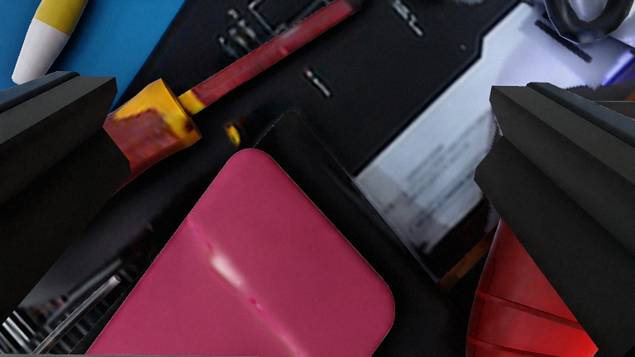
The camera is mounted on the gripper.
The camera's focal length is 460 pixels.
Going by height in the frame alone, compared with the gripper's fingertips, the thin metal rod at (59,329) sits lower.
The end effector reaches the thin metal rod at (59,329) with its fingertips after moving 89 mm left, 86 mm down and 19 mm forward.
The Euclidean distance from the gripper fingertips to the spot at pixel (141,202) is 89 mm.
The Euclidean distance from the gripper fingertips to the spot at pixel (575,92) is 119 mm.
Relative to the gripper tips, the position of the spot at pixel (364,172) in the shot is lower.
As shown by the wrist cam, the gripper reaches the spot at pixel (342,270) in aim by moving down.
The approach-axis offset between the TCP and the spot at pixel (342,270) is 21 mm.
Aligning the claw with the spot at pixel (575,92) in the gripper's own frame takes 101 mm right and 12 mm down.
